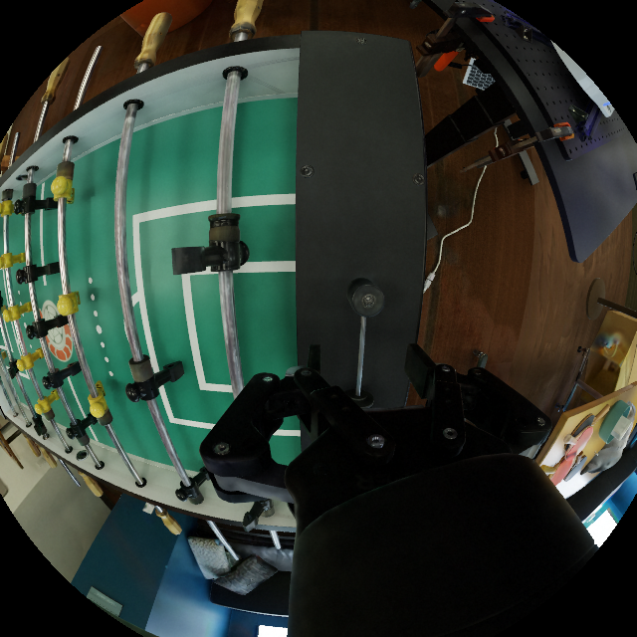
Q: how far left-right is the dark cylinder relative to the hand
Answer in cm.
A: right: 1.0 centimeters
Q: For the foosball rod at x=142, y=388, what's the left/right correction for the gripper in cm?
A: left: 27.3 centimeters
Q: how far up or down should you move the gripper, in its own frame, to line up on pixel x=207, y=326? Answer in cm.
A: down: 3.9 centimeters
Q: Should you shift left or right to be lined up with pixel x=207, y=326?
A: left
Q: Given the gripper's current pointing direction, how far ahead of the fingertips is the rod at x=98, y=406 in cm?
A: 7.5 centimeters
